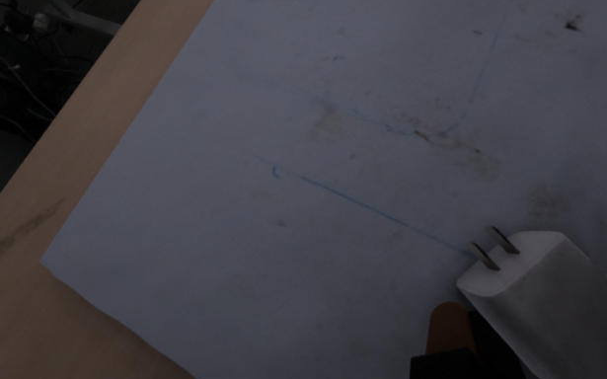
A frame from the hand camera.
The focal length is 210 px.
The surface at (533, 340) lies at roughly 87 mm from the camera.
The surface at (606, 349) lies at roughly 83 mm from the camera.
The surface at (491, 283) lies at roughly 97 mm from the camera.
